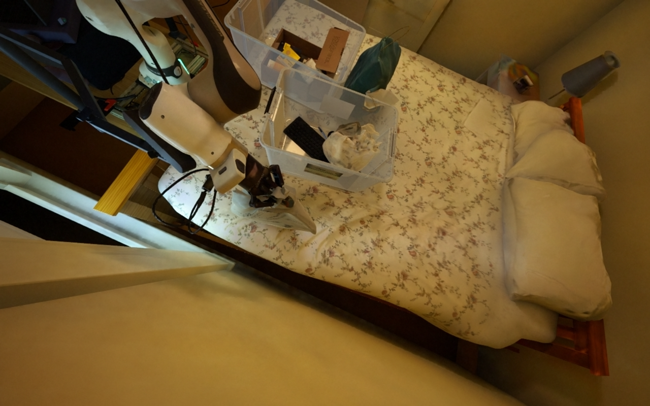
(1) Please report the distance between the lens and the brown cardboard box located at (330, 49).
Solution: Around 952 millimetres
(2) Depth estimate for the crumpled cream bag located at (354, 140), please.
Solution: Around 896 millimetres
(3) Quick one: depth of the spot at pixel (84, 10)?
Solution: Around 589 millimetres
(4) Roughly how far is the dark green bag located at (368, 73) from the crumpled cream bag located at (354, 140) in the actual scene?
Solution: Around 291 millimetres
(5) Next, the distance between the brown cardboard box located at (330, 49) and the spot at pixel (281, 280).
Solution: Around 1489 millimetres
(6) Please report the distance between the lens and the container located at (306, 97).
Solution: Around 968 millimetres
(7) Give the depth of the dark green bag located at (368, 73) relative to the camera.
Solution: Around 877 millimetres
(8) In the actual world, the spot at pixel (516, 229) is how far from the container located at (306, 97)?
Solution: Around 1268 millimetres
